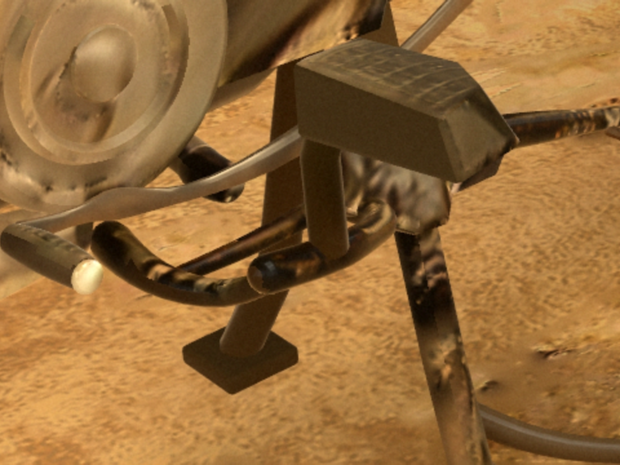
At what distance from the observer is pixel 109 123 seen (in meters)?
1.042

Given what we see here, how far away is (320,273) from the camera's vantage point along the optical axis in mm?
1072

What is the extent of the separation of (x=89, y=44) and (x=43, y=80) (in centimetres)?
2.2

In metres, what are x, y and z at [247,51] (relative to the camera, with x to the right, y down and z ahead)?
(-0.026, -0.075, 1.122)

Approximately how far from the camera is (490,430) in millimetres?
1308

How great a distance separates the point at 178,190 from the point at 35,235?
108 millimetres

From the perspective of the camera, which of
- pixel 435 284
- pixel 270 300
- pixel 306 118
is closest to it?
pixel 306 118

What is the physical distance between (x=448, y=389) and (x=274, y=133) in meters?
0.153

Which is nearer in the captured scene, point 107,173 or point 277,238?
point 107,173

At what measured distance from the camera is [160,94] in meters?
1.053

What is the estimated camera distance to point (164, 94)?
3.454ft

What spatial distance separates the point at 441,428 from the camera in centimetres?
129.0

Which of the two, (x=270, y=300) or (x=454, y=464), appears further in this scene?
(x=270, y=300)

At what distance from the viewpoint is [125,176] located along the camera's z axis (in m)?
1.059

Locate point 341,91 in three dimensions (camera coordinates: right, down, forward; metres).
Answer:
(0.012, -0.052, 0.994)

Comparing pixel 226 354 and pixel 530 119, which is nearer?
pixel 530 119

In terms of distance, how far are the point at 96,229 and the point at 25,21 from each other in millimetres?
171

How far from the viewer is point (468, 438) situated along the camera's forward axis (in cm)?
128.4

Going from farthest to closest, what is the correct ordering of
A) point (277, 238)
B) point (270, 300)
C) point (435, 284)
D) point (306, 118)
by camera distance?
point (270, 300), point (435, 284), point (277, 238), point (306, 118)

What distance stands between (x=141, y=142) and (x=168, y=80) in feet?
0.090

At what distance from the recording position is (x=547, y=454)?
1.307m

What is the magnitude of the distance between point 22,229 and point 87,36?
9.1 centimetres

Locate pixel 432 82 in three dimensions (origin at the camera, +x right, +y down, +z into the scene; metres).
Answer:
(0.044, -0.055, 0.983)
